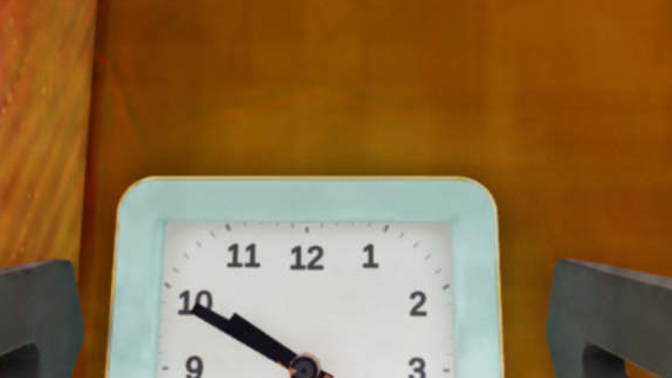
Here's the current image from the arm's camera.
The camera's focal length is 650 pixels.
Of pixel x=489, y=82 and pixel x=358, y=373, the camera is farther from pixel x=489, y=82.
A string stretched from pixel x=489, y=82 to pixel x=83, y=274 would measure nine centimetres.
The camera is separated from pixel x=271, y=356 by ten centimetres.
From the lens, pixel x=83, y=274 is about thirteen centimetres away.
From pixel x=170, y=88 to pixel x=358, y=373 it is seven centimetres.
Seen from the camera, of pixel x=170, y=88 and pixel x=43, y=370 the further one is pixel x=170, y=88.
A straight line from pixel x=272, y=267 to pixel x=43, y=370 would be four centimetres long.
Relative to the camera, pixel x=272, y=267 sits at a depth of ten centimetres.
